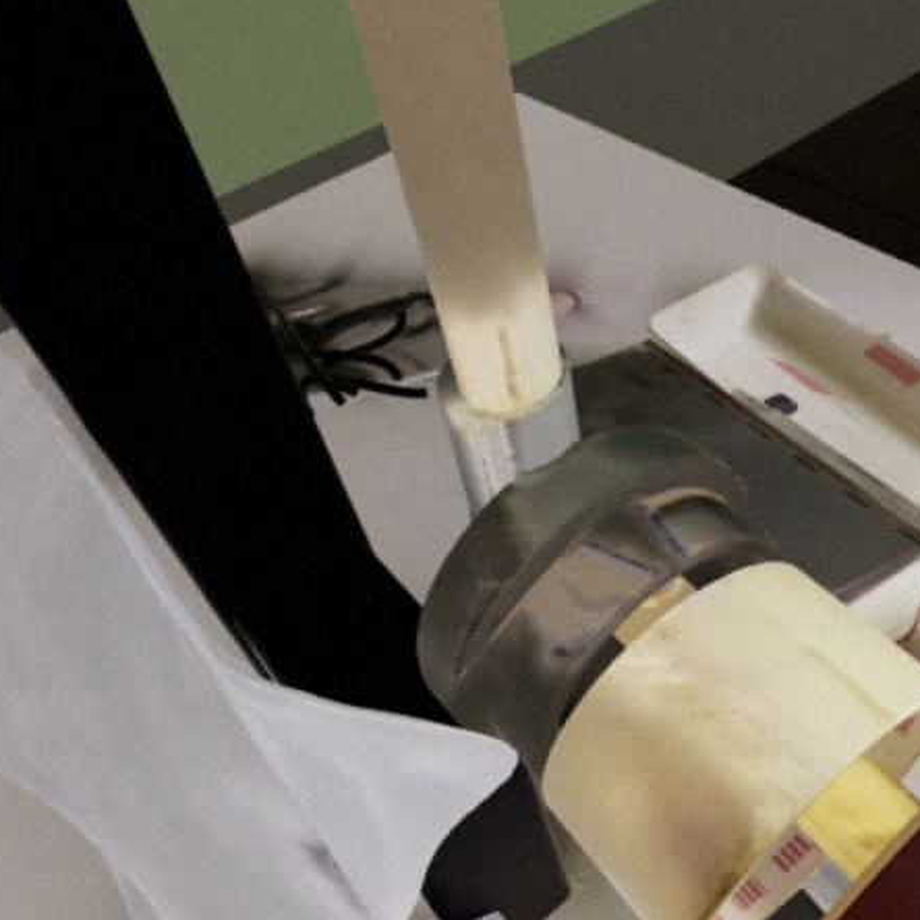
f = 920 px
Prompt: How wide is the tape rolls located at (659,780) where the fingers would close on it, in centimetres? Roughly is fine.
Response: 5 cm

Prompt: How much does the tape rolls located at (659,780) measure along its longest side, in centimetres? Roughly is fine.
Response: 8 cm

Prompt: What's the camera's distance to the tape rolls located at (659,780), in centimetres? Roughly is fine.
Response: 18 cm

